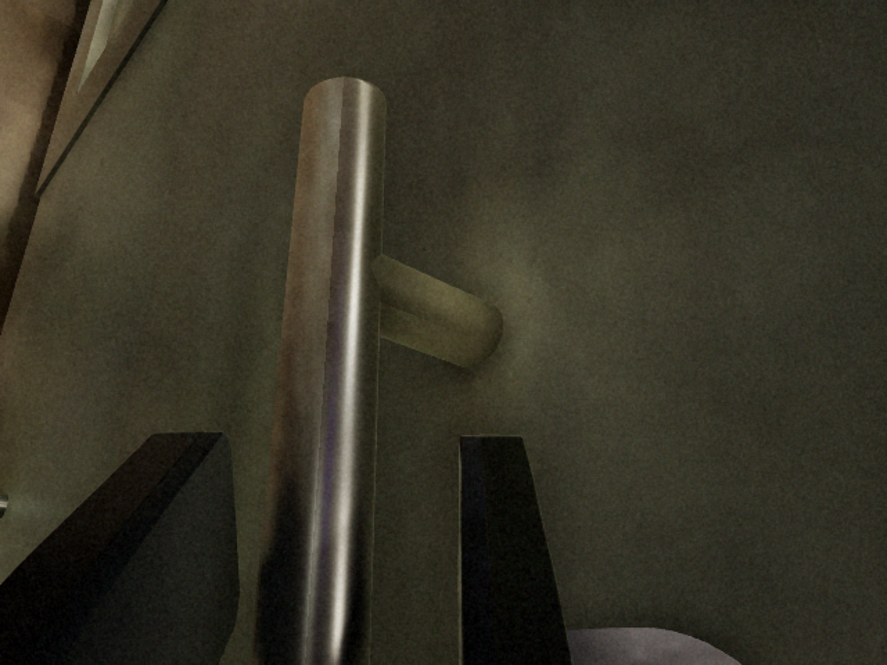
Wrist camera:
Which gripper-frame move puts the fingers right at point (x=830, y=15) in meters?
0.052 m right / 0.051 m up / 0.016 m forward
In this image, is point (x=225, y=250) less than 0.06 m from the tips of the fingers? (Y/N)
N
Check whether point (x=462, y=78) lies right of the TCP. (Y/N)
Y
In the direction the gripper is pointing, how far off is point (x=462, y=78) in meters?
0.068 m
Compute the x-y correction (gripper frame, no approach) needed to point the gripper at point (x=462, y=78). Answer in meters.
0.014 m right / 0.048 m up
